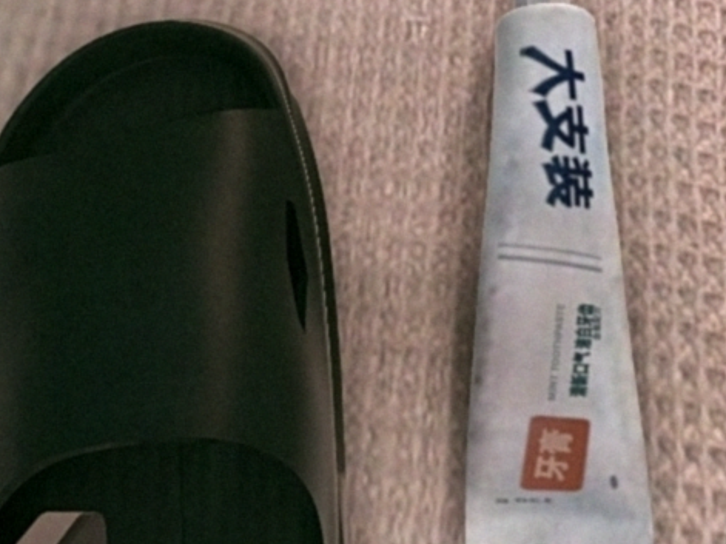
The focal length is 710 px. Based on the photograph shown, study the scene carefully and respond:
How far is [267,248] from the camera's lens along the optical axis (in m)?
0.19

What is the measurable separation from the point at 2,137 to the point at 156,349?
0.11 m

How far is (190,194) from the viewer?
0.19 m

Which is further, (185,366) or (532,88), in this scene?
(532,88)

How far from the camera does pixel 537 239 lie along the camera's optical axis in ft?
0.68

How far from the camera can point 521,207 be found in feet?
0.68

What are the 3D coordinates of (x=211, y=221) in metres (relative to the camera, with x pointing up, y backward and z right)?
(0.014, -0.185, -0.039)

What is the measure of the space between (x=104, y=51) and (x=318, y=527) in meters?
0.16

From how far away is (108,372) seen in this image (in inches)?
6.42

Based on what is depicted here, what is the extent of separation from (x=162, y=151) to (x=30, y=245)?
0.04 metres

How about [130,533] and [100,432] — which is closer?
[100,432]

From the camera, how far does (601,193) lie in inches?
8.20

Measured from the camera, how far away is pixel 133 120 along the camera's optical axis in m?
0.24

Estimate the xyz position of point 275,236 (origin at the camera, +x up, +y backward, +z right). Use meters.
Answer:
(0.011, -0.194, -0.023)

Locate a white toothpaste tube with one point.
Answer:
(523, 419)

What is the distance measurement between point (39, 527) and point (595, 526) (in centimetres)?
15.9

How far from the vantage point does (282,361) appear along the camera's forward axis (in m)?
0.18

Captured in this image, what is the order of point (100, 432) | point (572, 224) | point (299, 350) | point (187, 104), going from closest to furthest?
point (100, 432), point (299, 350), point (572, 224), point (187, 104)
